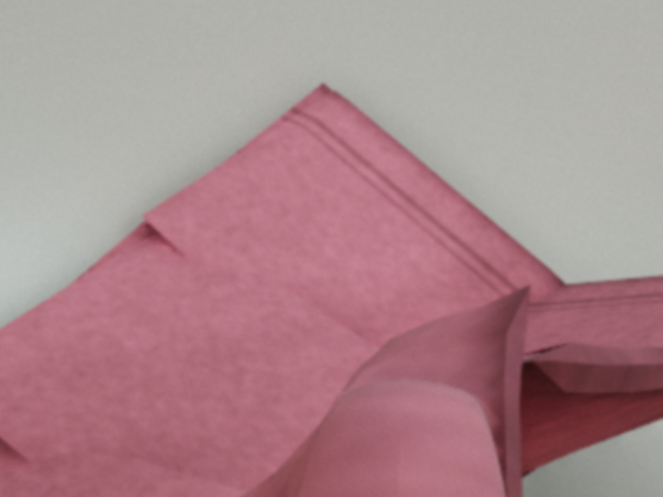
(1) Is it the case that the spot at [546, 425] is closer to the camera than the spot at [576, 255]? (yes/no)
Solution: Yes.
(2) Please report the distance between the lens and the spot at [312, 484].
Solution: Maybe 7.5 cm.
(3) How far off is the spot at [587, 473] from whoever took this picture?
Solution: 37.6 cm, roughly.
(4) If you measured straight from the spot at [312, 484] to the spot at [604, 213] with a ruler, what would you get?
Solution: Somewhere around 35.4 cm.
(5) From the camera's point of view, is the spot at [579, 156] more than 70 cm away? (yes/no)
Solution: No.
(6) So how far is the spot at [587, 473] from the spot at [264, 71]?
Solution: Roughly 14.8 cm in a straight line.
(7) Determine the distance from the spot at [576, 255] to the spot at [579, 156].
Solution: Estimated: 3.6 cm.
